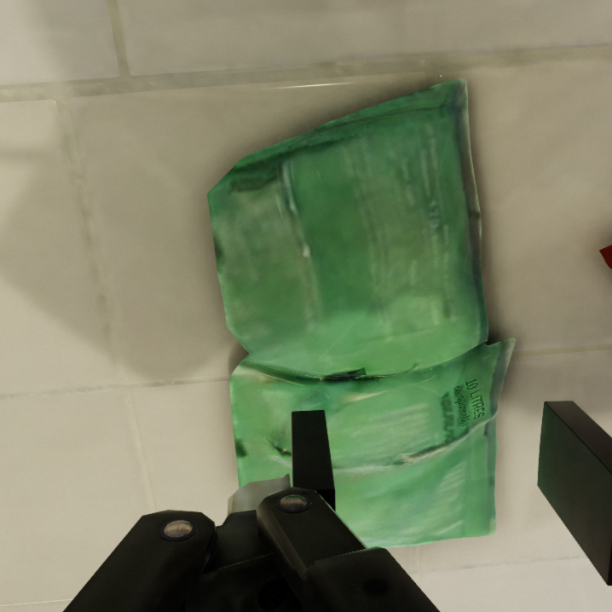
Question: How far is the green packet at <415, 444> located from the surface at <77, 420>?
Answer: 0.124 meters

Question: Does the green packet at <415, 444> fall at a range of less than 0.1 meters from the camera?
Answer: no

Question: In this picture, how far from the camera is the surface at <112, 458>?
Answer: 0.279 meters

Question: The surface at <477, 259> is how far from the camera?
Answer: 0.238 meters

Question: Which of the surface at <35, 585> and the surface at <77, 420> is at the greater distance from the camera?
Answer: the surface at <35, 585>

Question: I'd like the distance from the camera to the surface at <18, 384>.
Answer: 0.260 meters

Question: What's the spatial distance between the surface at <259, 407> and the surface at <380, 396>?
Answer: 0.042 meters

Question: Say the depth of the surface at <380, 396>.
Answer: 0.249 meters

